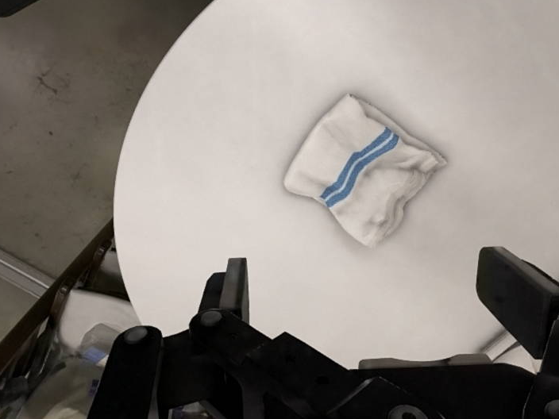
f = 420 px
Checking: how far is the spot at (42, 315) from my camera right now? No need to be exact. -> 35 in
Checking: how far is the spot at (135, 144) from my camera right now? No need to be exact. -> 23 in
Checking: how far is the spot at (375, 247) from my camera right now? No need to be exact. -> 24 in
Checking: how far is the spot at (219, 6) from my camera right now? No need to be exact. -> 19 in
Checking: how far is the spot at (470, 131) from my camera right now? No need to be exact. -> 21 in
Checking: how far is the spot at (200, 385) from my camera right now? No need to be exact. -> 4 in
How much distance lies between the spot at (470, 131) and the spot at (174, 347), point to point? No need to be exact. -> 21 in
